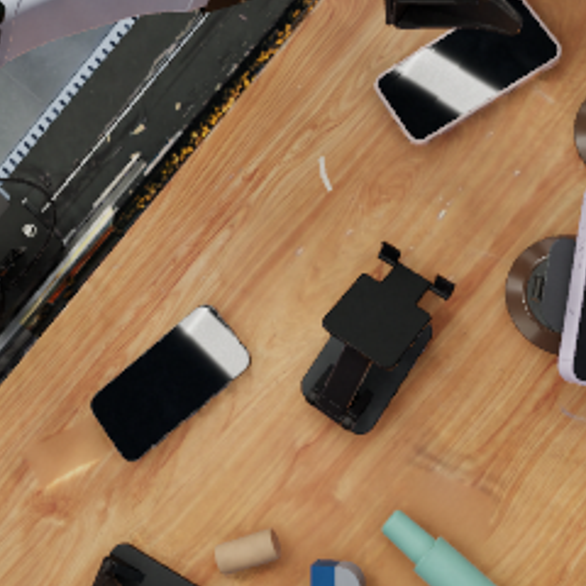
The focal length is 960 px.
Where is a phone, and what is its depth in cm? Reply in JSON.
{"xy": [191, 347], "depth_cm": 84.6}
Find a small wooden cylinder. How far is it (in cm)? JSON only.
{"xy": [240, 560], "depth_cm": 77.7}
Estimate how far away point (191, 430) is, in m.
0.838
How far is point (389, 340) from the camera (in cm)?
72.4
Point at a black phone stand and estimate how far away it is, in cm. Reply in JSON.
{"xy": [357, 362], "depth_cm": 74.7}
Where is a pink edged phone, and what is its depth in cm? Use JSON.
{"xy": [474, 57], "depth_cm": 82.4}
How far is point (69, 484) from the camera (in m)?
0.860
